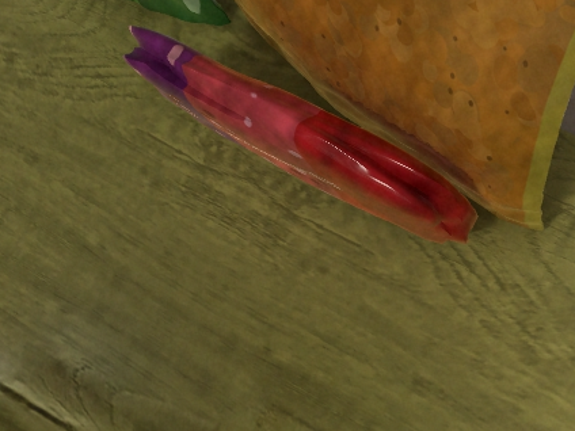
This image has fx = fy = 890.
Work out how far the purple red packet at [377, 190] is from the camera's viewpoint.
Maybe 0.307m.
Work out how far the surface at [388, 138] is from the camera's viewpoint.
Maybe 0.387m.
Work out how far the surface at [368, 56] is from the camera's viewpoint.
Maybe 0.314m.
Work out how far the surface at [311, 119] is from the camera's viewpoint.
Maybe 0.317m.
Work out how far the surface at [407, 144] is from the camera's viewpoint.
Maybe 0.350m.
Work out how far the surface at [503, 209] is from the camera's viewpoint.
Maybe 0.333m.
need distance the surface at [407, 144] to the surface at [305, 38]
0.057m
